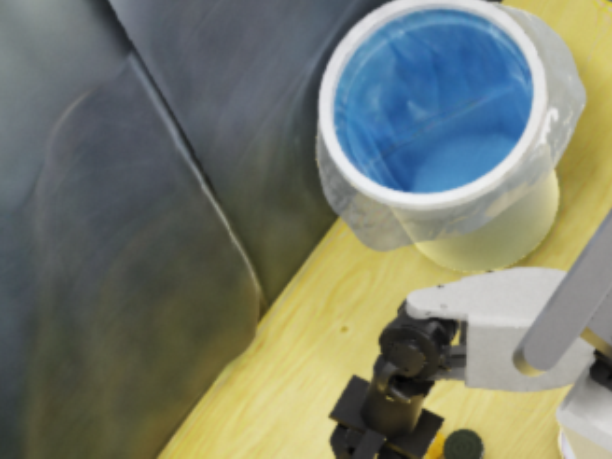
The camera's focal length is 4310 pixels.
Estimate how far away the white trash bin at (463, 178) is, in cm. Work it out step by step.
Physical size: about 25.6 cm
Opposite edges: (319, 97), (561, 158)
Size in the image = sqrt((561 - 319)^2 + (158 - 97)^2) = 250 px
Depth = focal length * physical size / size in the image = 4310 * 25.6 / 250 = 441.3 cm
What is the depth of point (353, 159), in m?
4.39
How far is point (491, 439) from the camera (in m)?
4.46
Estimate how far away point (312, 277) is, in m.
4.59
